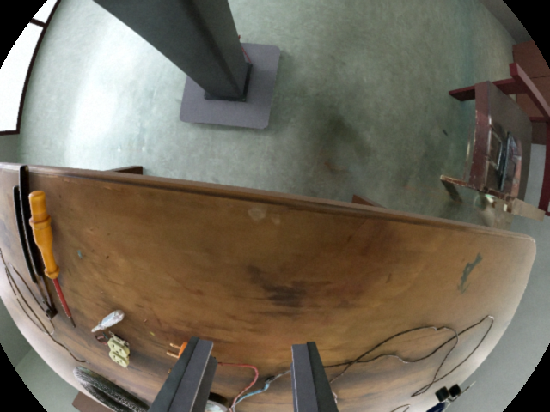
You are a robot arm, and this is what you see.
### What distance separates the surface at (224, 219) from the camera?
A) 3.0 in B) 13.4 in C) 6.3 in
C)

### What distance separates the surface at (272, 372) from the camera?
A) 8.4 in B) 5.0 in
A)

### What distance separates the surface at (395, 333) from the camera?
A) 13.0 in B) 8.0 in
B)

